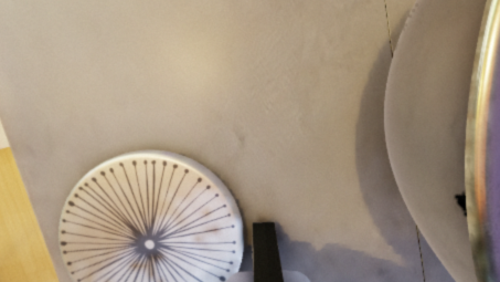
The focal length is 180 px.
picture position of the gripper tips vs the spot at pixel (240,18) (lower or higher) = Lower.
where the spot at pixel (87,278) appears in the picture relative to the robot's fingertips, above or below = Below.
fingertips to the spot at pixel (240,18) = 124 mm.
